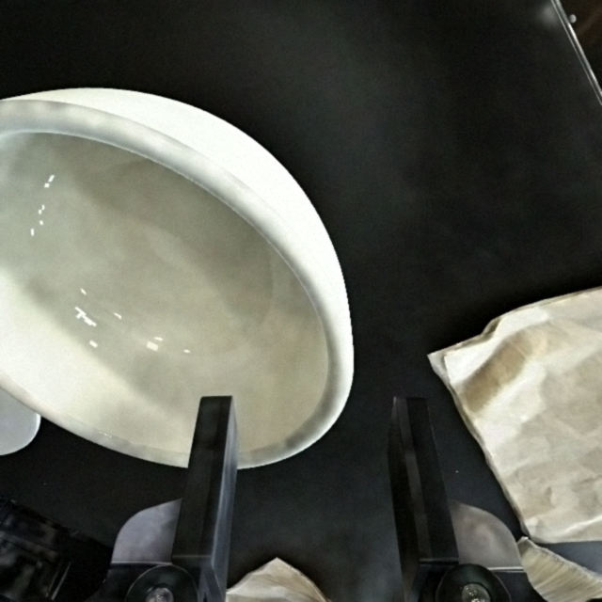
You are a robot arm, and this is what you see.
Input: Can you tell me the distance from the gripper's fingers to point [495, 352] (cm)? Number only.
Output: 10.1
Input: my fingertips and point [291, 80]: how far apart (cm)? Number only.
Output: 9.6
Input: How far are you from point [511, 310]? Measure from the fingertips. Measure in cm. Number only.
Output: 10.0
